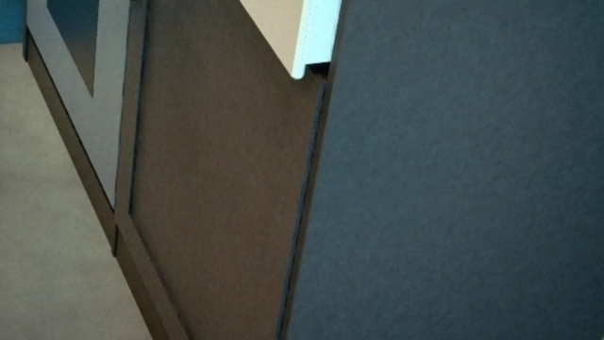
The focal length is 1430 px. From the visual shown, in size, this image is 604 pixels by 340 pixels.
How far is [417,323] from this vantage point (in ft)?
3.278

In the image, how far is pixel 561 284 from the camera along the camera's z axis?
1.037 metres

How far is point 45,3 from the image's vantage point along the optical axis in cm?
144.8

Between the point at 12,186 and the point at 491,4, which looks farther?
the point at 12,186

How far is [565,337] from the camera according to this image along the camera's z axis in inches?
42.53

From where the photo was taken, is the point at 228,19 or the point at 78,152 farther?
the point at 78,152

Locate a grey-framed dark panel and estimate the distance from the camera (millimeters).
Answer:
(92, 36), 1301 millimeters

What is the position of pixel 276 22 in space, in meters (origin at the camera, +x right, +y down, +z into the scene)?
(-0.015, -0.087, 0.841)

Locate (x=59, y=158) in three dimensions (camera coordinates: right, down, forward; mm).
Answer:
(-245, -12, 1446)

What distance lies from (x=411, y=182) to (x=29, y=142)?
0.653 meters

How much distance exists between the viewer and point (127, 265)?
130.2cm

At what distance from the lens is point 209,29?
3.320 ft

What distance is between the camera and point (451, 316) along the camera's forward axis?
101.0cm

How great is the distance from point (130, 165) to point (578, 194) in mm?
421

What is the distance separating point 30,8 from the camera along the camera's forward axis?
1.513 metres

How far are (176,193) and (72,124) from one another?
0.326 meters

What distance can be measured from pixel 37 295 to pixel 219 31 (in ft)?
1.311

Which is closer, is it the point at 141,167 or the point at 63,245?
the point at 141,167
